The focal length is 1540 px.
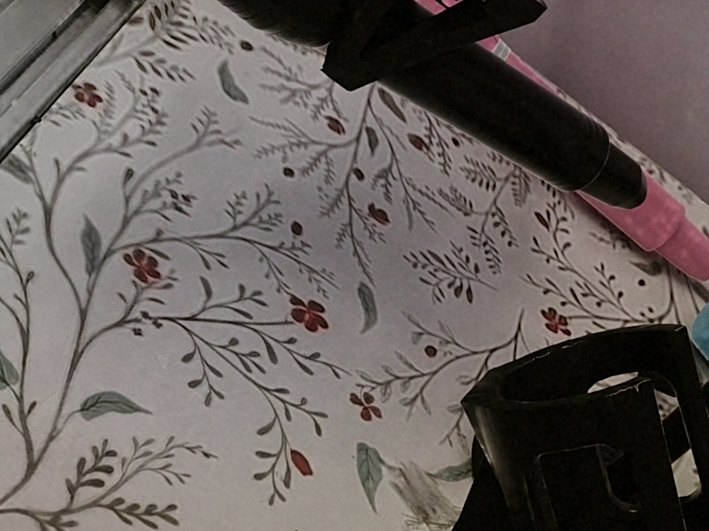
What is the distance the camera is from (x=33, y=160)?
589 millimetres

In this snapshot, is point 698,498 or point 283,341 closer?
point 698,498

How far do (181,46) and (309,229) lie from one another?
4.32 inches

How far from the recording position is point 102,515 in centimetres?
49.2

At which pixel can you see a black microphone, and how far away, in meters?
(541, 128), 0.615 meters

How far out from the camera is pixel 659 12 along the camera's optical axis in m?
0.97

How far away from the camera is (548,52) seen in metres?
1.00

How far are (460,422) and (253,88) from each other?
7.51 inches

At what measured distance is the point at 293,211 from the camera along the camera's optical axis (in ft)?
2.21

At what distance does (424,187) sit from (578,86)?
0.28m

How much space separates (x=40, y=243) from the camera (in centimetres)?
56.0

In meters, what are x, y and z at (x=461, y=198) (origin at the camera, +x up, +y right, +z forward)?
(0.033, 0.053, 0.770)

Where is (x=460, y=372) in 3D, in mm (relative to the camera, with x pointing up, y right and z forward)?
(-46, 46, 667)

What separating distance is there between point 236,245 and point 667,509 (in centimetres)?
39.2

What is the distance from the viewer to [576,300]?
0.77 metres

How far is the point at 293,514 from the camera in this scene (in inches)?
21.47

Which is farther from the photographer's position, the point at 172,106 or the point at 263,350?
the point at 172,106

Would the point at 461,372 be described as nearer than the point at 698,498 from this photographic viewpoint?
No
